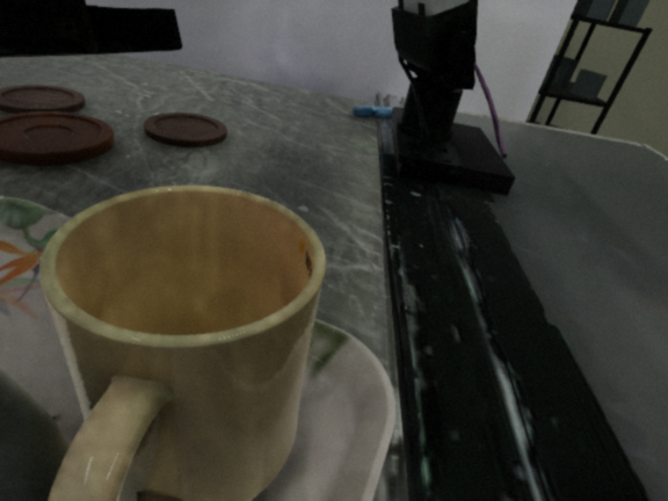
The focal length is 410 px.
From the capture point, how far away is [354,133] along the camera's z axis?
22.21 inches

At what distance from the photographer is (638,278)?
0.36m

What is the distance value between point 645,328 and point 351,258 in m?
0.22

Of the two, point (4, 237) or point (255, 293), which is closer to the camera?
point (255, 293)

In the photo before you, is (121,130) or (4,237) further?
(121,130)

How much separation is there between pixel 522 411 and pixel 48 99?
560 millimetres

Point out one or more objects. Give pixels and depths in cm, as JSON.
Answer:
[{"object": "reddish brown coaster", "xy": [24, 140], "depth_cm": 36.4}, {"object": "yellow cup", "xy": [172, 353], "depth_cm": 9.5}]

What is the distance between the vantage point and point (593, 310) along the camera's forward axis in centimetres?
30.7

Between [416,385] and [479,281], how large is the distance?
0.12 meters

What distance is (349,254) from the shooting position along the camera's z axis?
0.32 meters

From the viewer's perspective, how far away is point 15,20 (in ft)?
0.60

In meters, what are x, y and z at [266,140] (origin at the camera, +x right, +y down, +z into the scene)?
(-0.081, -0.131, 0.489)

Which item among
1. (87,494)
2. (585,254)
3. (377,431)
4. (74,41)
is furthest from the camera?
(585,254)

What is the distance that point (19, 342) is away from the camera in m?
0.20

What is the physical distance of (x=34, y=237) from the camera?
26.2cm

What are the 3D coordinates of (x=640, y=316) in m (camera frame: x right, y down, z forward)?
(0.233, 0.050, 0.311)

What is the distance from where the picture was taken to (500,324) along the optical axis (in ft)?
0.90

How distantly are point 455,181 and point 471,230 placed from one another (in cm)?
9.9
